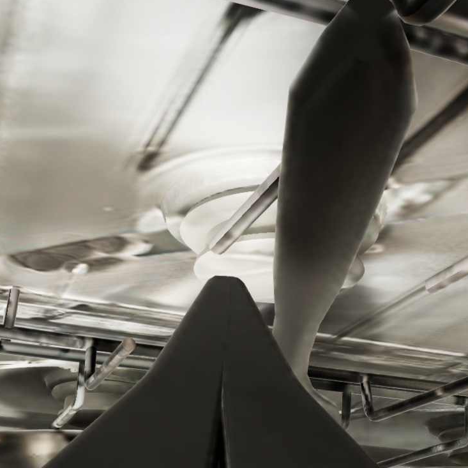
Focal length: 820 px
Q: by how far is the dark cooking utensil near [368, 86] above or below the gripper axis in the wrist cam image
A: up by 30 mm
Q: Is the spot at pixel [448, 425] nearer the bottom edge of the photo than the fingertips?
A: yes
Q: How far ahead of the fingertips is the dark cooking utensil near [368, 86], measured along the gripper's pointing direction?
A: 11 mm
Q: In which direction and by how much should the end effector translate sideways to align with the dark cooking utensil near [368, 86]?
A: right by 19 mm
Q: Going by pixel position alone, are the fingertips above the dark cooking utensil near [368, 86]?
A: no
